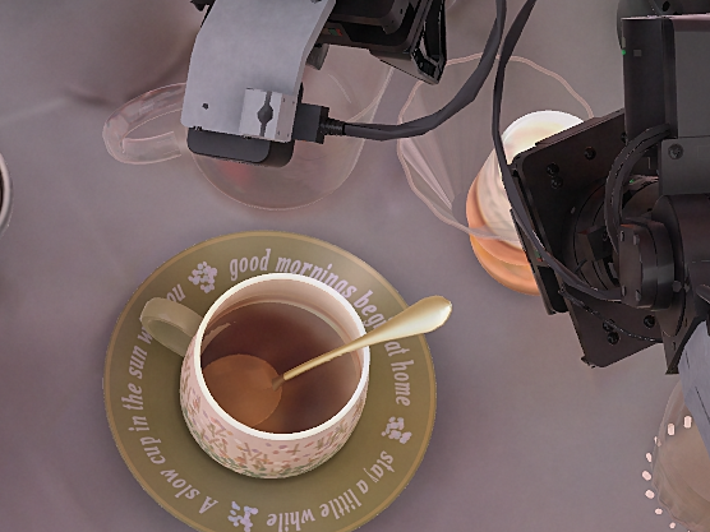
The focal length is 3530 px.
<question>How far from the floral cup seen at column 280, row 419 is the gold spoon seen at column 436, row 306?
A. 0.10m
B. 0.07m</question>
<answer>A.</answer>
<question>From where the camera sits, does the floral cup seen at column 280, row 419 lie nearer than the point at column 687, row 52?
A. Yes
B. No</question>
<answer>B.</answer>
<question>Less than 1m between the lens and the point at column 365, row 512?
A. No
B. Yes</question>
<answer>A.</answer>
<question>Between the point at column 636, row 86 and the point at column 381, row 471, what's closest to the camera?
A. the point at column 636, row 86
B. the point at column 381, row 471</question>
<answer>A.</answer>
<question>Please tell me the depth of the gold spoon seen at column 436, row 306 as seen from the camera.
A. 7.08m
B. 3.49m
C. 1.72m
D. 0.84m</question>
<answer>C.</answer>
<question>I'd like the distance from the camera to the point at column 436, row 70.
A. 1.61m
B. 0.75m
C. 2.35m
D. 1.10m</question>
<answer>A.</answer>
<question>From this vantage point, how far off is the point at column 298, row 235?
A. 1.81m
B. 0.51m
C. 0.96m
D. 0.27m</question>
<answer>A.</answer>
